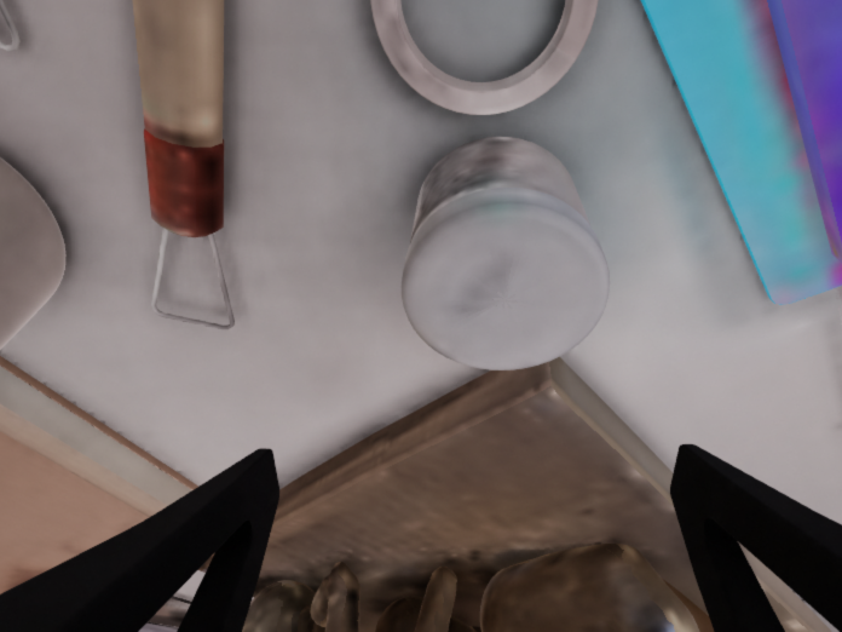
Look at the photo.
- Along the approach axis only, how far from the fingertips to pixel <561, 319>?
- 1.8 in
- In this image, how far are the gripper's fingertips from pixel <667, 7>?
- 5.4 in
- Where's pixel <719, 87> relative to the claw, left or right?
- right
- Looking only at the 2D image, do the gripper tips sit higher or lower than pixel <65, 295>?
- lower
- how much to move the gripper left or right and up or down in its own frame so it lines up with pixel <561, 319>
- 1.1 in to the right, 0.6 in up
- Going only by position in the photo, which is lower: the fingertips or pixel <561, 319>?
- the fingertips
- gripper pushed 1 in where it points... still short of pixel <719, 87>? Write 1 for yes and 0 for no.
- 1
